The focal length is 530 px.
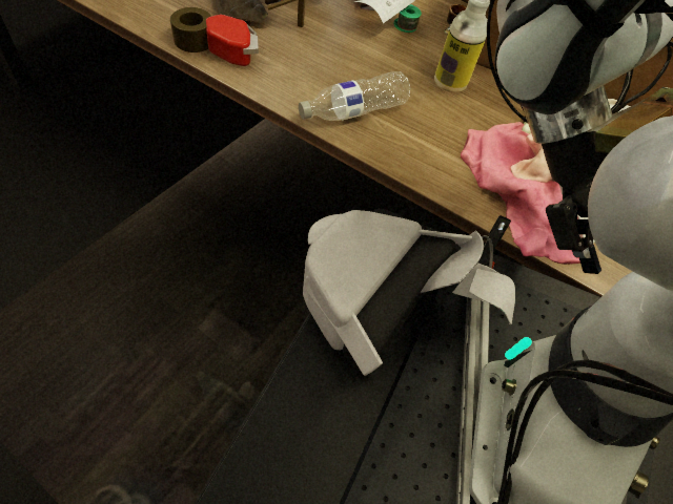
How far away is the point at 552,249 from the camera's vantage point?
0.831 meters

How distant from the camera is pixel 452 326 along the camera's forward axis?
2.232 feet

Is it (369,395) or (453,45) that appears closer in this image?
(369,395)

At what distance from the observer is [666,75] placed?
3.111ft

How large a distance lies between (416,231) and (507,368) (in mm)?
194

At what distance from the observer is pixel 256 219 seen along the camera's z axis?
65.85 inches

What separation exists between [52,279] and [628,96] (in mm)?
1493

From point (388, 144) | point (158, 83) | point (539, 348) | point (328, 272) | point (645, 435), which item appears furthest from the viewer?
point (158, 83)

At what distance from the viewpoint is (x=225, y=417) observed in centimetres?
132.0

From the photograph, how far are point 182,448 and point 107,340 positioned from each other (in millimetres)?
363

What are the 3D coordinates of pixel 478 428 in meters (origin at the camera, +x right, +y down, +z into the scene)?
(0.155, 0.192, 0.571)

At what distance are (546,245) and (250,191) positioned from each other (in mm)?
1107

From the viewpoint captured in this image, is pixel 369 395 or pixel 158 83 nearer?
pixel 369 395

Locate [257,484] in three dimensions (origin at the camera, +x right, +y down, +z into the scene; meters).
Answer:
(-0.086, 0.251, 0.567)

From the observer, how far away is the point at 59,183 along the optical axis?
1.682m

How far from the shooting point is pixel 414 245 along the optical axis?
2.164ft

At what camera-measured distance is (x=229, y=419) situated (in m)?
1.318
